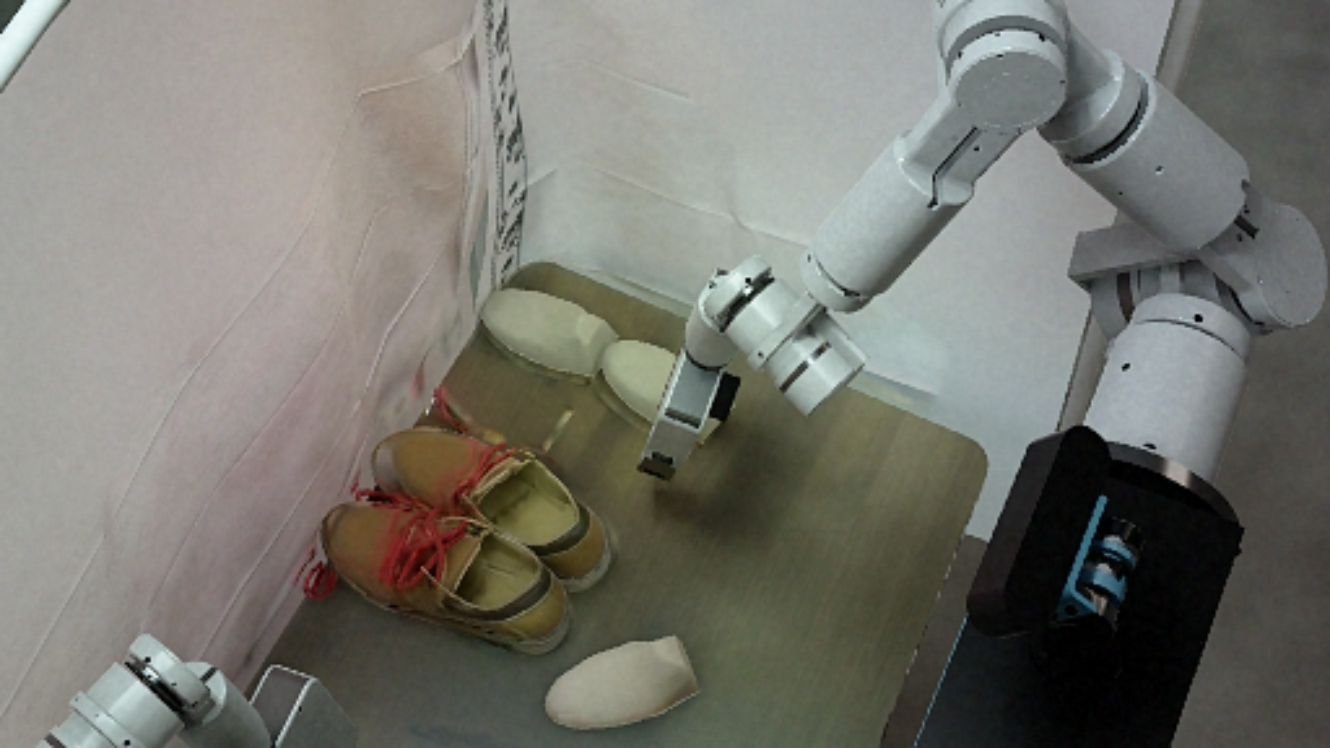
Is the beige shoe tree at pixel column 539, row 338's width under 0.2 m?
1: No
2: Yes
2: Yes
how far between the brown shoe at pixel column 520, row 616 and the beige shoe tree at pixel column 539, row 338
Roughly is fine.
0.3 m
